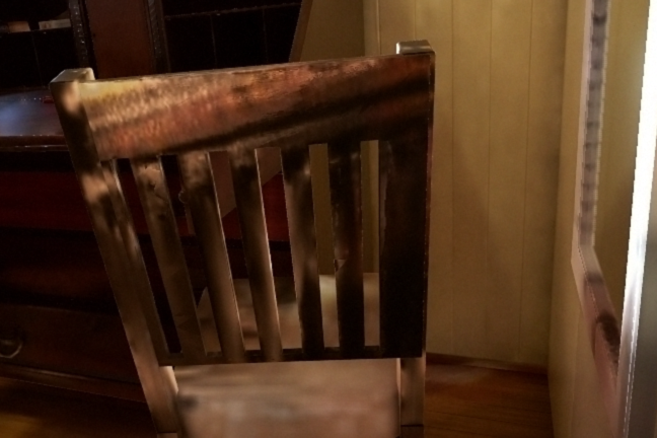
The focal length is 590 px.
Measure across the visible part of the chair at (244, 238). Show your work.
Real size ~ 32.0 cm
Edge pixels: (96, 238), (429, 238)
Apparent size = 429 - 96 = 333 px
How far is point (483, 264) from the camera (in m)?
1.497
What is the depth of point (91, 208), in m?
0.558
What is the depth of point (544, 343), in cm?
150.5
